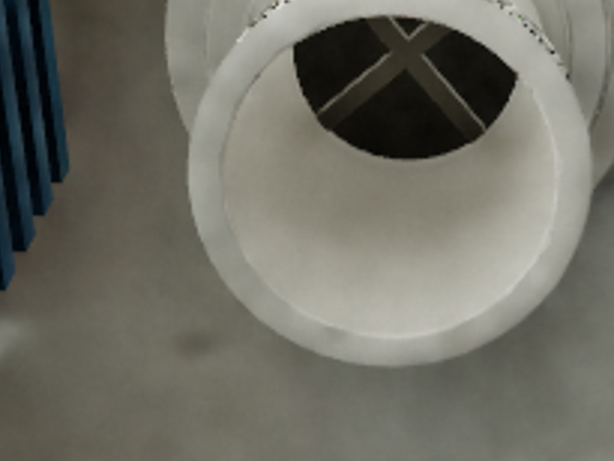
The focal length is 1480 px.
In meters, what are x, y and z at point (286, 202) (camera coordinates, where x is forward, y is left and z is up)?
(0.123, 0.002, 0.002)

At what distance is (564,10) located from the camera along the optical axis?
14.5 cm

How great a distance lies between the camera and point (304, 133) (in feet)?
0.465

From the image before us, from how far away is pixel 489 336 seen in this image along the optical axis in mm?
107

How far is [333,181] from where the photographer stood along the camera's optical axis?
138 mm

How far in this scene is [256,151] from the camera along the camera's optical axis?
0.120 m

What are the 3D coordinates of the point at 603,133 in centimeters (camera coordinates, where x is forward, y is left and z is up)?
(15.3, -3.1, 1.0)

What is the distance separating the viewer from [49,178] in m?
0.086

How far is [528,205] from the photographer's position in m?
0.114

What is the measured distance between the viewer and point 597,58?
147 mm

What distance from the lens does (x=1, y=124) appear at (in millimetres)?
78

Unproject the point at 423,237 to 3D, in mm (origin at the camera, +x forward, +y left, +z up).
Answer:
(127, -10, -1)
